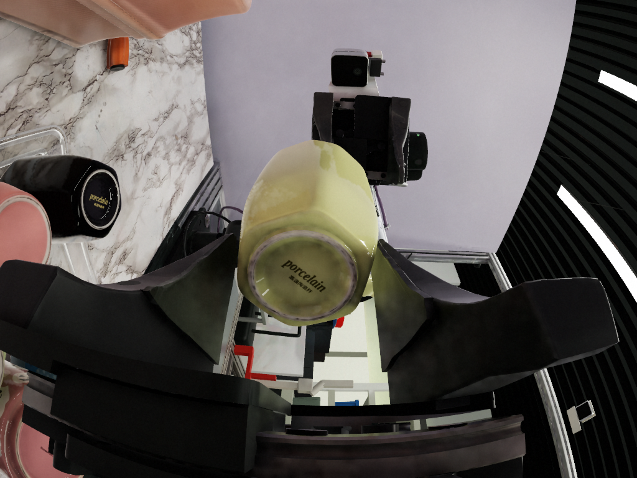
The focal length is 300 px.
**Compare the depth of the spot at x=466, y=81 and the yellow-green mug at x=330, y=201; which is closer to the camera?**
The yellow-green mug at x=330, y=201, I think.

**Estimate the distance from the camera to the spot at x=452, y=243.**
979mm or so.

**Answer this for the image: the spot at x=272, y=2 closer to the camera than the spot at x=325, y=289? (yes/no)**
no

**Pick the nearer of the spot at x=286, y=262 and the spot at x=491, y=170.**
The spot at x=286, y=262 is in front.

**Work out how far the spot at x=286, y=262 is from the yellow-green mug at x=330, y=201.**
About 32mm.

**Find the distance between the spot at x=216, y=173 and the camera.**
Close to 800mm.

